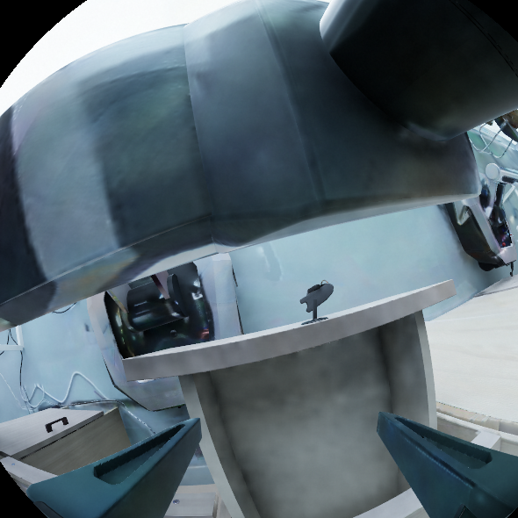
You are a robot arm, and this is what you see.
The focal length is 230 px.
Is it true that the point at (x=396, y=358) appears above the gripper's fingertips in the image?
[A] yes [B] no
[A]
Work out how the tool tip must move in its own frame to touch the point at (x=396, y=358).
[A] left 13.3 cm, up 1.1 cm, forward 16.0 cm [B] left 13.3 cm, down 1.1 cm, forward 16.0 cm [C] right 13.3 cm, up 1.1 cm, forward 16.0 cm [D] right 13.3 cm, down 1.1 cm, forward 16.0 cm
[D]
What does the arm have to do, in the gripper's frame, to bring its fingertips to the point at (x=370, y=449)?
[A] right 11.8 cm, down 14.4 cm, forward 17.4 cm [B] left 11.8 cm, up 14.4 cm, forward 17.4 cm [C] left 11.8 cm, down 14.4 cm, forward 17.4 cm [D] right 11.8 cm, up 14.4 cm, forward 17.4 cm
[A]
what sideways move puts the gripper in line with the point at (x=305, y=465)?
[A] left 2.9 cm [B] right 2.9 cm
[B]
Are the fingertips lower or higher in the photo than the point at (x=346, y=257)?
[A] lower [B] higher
[A]
